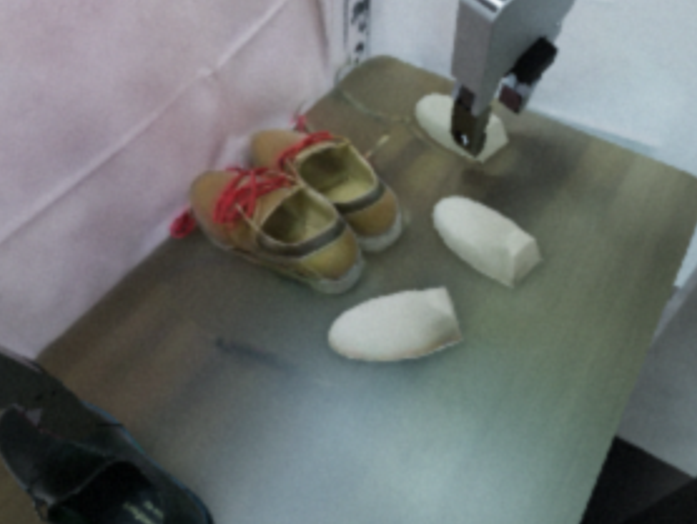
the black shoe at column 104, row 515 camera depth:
22.7 in
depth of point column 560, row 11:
21.5 in
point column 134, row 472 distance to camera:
23.6 in
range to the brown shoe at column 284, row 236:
28.2 in
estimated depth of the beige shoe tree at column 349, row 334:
24.8 in
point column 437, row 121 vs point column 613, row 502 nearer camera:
point column 437, row 121
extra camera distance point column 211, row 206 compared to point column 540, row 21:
7.7 in
